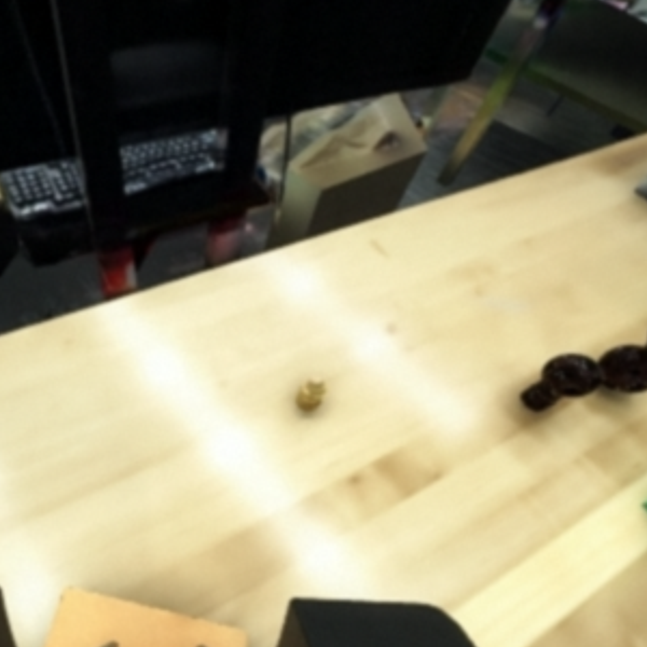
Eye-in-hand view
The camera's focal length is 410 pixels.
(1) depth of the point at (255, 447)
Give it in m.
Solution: 0.233
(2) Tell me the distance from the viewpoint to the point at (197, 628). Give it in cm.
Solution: 13.7
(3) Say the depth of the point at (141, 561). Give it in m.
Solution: 0.171
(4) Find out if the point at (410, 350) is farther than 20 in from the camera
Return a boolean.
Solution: false
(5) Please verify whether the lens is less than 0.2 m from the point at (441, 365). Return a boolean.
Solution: false
